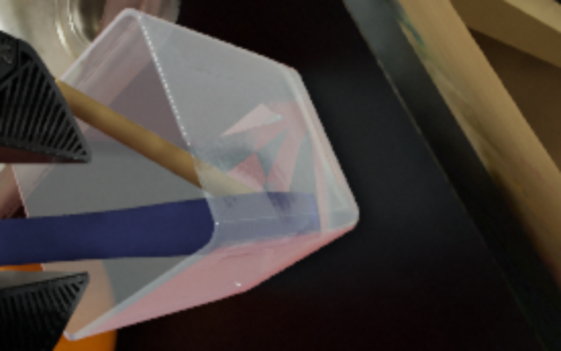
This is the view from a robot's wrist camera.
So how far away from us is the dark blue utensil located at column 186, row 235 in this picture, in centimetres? 23.4 centimetres.
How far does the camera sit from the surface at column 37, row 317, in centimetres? Around 16.7 centimetres.
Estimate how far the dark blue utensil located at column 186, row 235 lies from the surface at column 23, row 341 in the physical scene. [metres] Roughly 0.080 metres.
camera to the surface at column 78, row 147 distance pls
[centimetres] 19.3 centimetres from the camera.
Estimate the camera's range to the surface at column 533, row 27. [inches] I'd estimate 26.5 inches.
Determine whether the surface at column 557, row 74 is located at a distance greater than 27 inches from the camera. Yes
